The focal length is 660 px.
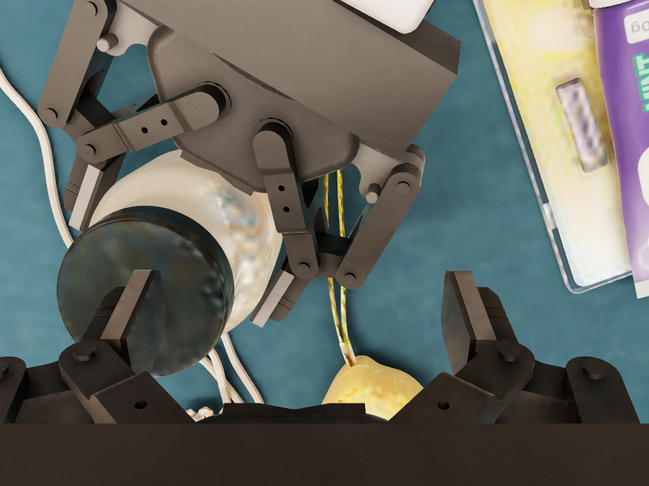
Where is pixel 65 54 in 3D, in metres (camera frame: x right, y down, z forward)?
(-0.093, -0.068, 0.238)

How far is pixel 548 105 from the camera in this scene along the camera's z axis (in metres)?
0.298

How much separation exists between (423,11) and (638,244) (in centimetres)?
20.8

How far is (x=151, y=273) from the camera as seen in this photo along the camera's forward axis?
0.193 metres

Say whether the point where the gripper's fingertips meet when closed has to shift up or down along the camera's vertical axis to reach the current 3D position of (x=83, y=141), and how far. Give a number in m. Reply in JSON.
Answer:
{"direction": "up", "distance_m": 0.053}

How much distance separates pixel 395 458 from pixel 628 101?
10.34 inches

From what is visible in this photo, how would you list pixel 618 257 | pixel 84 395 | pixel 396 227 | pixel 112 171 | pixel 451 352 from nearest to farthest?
1. pixel 84 395
2. pixel 451 352
3. pixel 396 227
4. pixel 112 171
5. pixel 618 257

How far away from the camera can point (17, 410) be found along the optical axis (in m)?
0.146

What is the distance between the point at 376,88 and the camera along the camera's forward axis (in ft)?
0.501

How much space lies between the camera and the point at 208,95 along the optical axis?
22.7 cm

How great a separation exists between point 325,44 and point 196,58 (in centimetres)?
9.4

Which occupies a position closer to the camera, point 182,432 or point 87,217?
point 182,432

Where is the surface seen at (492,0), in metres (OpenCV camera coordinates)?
(0.073, -0.105, 0.286)

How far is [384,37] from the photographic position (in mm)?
146

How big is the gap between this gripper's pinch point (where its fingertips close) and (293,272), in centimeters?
6.4

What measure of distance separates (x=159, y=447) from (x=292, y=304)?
24.5 cm

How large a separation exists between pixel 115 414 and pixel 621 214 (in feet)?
0.851

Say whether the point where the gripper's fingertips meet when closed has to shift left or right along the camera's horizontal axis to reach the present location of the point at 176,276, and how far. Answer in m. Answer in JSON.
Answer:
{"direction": "left", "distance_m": 0.047}

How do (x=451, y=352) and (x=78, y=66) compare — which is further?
(x=78, y=66)

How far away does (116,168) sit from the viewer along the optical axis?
0.282m

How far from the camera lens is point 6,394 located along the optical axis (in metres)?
0.145

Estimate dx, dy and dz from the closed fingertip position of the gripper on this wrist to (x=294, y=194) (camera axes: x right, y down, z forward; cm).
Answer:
(-0.4, -3.1, 3.7)

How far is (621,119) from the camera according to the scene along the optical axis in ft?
0.892

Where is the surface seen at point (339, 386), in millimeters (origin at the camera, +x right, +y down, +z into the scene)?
(8, 71, 330)

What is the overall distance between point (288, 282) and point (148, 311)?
0.097 m

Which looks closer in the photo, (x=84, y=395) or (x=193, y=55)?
(x=84, y=395)

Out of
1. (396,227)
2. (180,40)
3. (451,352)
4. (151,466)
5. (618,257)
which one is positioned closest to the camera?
(151,466)
